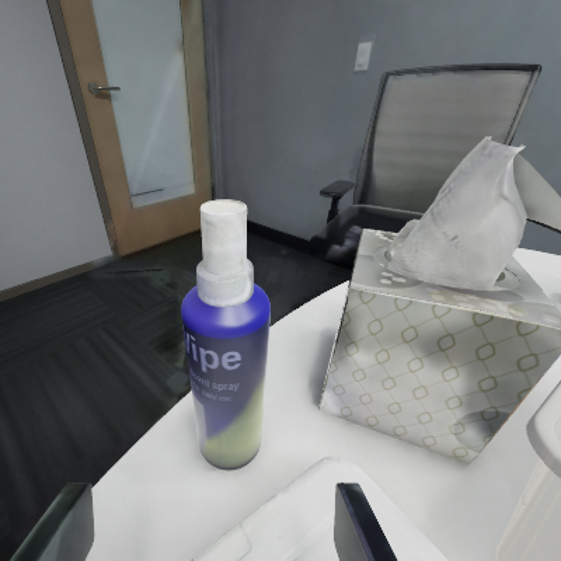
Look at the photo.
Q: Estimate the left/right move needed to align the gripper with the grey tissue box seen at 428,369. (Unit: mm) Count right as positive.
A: 132
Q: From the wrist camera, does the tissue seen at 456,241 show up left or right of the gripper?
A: right
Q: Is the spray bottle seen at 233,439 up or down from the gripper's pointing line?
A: down
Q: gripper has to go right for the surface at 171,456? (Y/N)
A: N
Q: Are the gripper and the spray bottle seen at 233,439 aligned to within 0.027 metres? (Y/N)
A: N
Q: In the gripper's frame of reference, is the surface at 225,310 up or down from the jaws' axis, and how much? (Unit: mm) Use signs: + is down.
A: -49
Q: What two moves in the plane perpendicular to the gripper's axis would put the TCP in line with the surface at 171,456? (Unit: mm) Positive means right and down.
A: (-45, 79)
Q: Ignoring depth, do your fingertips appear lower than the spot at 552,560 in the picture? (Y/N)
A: N
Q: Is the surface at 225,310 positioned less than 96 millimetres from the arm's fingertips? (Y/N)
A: Y
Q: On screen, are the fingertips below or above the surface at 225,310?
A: below
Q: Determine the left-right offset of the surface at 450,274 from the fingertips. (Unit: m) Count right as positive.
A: 0.144
